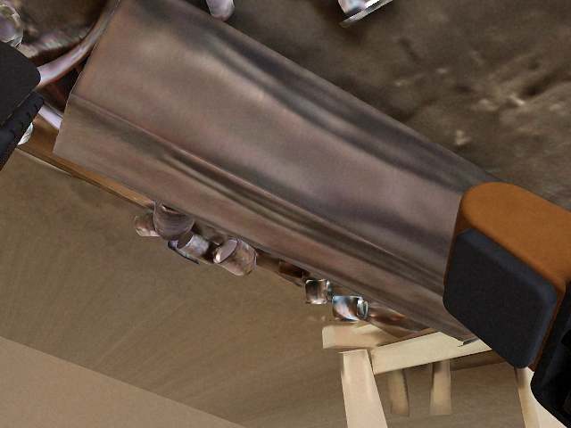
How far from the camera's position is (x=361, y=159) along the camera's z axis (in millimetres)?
252

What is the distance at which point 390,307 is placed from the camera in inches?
11.93

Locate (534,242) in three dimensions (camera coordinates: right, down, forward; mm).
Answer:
(45, 5, 115)

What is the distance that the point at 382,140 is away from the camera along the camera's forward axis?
25.9 cm

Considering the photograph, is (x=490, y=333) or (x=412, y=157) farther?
(x=412, y=157)

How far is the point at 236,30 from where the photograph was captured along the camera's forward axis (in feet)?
0.80

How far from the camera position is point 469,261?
0.12 m

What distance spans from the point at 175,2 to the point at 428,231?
0.428 ft

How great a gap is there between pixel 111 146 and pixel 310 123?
0.245ft

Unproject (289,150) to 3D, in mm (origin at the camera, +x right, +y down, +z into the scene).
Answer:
(1, -24, 239)

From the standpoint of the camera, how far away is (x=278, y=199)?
233 mm

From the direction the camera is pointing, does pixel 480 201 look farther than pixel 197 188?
No

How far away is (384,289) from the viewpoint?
284mm

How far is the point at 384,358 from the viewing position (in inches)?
74.59

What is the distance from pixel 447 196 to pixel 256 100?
89 millimetres

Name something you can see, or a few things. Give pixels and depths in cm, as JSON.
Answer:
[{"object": "curled shaving", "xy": [230, 259], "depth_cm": 37.3}]

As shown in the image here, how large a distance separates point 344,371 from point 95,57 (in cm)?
191.8

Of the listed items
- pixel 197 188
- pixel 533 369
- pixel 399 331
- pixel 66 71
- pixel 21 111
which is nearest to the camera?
pixel 21 111
